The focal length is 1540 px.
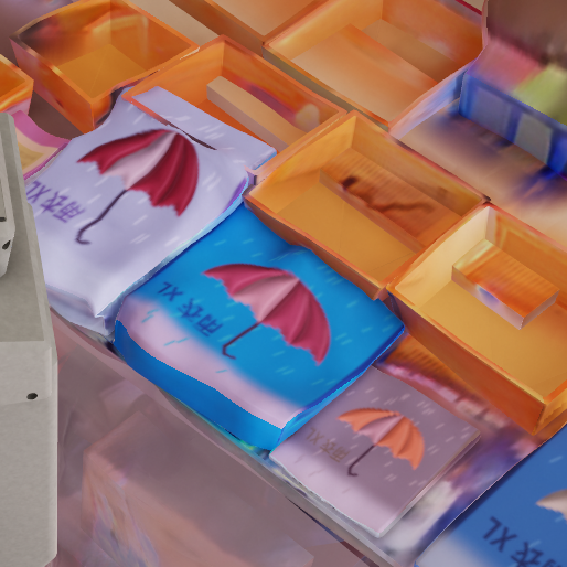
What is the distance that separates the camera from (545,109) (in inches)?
101.57

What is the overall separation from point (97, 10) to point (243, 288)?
0.669 meters

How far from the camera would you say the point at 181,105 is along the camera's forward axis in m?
2.524

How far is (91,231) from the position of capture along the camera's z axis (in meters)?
2.343

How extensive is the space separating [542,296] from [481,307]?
0.315ft

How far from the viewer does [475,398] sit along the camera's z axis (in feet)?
7.530

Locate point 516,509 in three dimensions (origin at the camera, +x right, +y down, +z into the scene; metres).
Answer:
(0.319, 0.308, 2.104)

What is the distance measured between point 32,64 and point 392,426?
0.898 meters

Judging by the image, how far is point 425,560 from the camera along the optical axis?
2.037 meters

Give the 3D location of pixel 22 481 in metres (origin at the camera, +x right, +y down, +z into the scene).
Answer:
(-0.216, 0.164, 1.282)

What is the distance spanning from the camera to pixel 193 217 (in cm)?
236.0

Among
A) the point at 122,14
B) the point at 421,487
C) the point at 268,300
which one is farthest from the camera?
the point at 122,14

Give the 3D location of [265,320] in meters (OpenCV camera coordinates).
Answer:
(-0.027, 0.055, 2.314)

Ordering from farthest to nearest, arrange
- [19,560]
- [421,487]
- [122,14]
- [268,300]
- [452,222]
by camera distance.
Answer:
1. [122,14]
2. [452,222]
3. [268,300]
4. [421,487]
5. [19,560]

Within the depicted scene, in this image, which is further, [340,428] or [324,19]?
[324,19]

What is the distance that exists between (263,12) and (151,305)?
806 mm

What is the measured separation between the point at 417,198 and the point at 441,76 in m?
0.367

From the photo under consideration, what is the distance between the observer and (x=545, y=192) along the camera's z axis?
2580mm

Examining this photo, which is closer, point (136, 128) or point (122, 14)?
point (136, 128)

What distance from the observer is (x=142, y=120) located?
8.107 feet

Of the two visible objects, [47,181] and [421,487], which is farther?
[47,181]

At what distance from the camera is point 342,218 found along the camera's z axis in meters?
2.525

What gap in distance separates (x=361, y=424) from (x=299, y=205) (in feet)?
1.509
